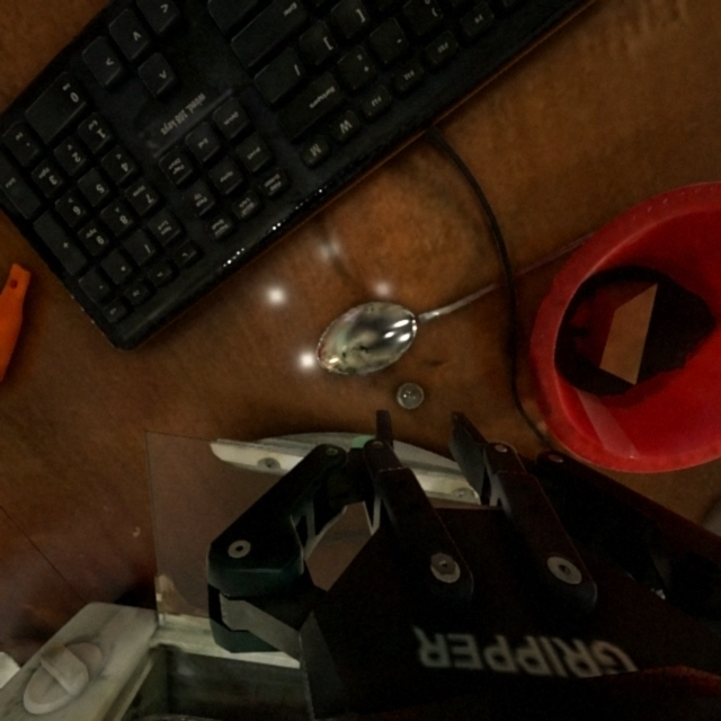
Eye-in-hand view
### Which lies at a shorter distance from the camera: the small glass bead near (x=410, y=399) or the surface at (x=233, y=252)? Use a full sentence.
Comparing the small glass bead near (x=410, y=399) with the surface at (x=233, y=252), the nearer to the camera is the surface at (x=233, y=252).

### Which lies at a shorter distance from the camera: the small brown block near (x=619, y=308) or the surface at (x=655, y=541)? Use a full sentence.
Comparing the small brown block near (x=619, y=308) with the surface at (x=655, y=541), the nearer to the camera is the surface at (x=655, y=541).

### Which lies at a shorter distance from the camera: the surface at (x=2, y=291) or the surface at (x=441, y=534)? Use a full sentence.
Comparing the surface at (x=2, y=291) with the surface at (x=441, y=534), the nearer to the camera is the surface at (x=441, y=534).

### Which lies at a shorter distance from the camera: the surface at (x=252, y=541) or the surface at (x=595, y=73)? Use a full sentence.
Comparing the surface at (x=252, y=541) with the surface at (x=595, y=73), the nearer to the camera is the surface at (x=252, y=541).

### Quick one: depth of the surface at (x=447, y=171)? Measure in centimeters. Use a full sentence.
In this image, the depth of the surface at (x=447, y=171) is roughly 17.2 cm.

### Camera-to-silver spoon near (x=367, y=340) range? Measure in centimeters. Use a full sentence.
The distance between the lens and the silver spoon near (x=367, y=340) is 19.3 cm.

